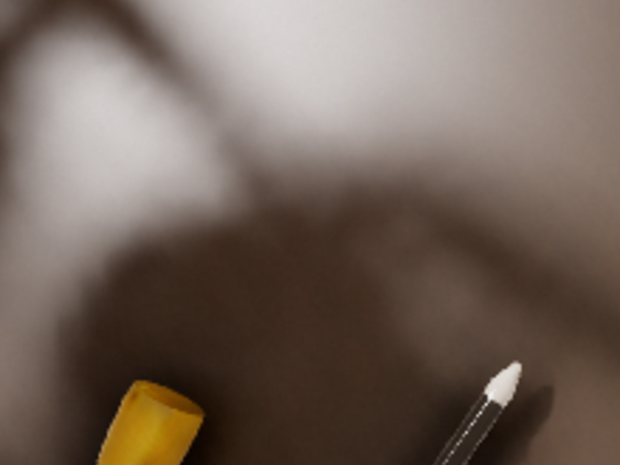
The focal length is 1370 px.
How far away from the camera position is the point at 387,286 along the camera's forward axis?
277mm

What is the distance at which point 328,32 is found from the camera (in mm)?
288

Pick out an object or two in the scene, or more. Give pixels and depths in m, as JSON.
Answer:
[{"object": "small yellow screwdriver", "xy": [164, 441], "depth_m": 0.274}]

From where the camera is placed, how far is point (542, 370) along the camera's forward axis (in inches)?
10.43

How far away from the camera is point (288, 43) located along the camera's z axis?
0.291m

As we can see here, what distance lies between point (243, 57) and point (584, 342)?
9.4cm

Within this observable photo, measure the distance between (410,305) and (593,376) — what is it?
0.129 ft

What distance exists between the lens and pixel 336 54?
0.287 metres

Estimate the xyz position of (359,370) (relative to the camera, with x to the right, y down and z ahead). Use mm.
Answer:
(10, 28, 277)

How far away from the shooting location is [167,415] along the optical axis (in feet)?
0.895

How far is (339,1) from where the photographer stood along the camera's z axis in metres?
0.288

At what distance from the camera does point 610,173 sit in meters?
0.265

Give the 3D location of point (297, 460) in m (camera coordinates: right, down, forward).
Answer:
(-0.002, 0.046, 0.279)

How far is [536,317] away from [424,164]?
0.039 m

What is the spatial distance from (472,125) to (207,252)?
6.2 centimetres
